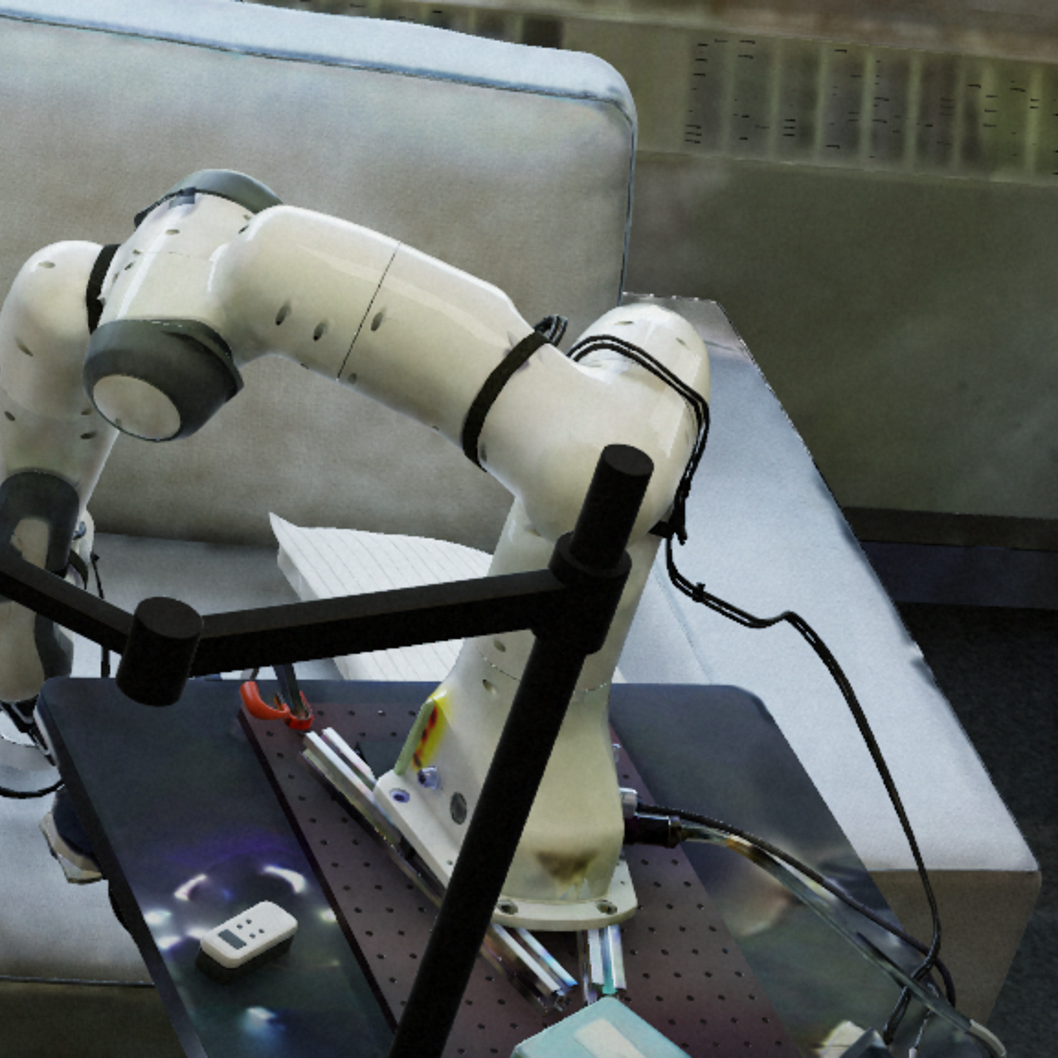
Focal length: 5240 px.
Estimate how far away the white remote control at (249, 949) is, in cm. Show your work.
Actual span ≈ 4.0 cm
Edges: (231, 918), (259, 967)
Apparent span = √((259 - 231)² + (967 - 918)²) = 56 px
Distance from the camera = focal length · actual span / apparent span = 5240 · 4.0 / 56 = 374.3 cm
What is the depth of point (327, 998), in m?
3.69
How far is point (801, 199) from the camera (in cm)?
518.4
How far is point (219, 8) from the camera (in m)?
4.72
